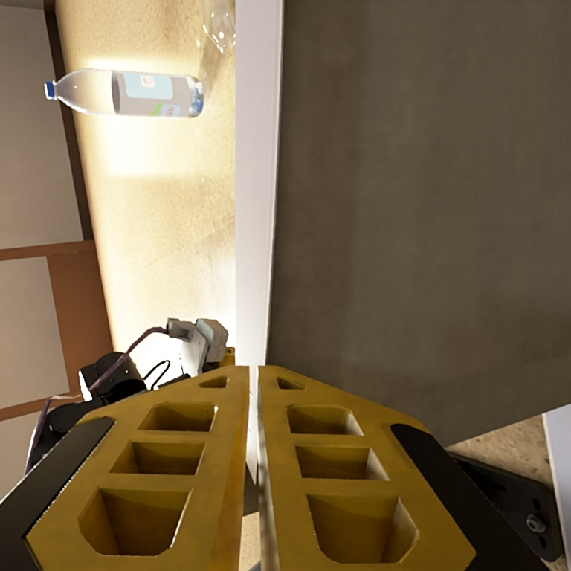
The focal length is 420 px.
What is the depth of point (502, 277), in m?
0.174
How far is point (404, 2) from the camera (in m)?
0.133
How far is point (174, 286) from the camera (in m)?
1.389
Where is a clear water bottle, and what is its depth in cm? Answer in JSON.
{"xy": [183, 91], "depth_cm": 89.4}
